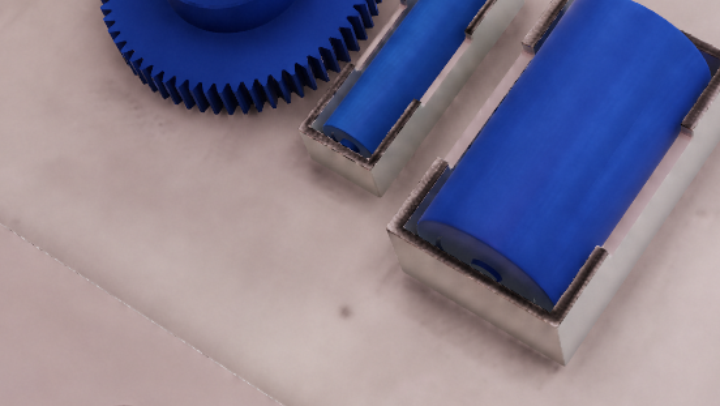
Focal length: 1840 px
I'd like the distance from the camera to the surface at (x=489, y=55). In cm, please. Roughly 39.3 cm.
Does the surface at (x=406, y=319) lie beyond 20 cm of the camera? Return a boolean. true
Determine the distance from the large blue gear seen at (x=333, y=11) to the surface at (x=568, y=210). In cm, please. That's roughly 7.9 cm.
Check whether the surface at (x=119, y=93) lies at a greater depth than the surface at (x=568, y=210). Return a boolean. true
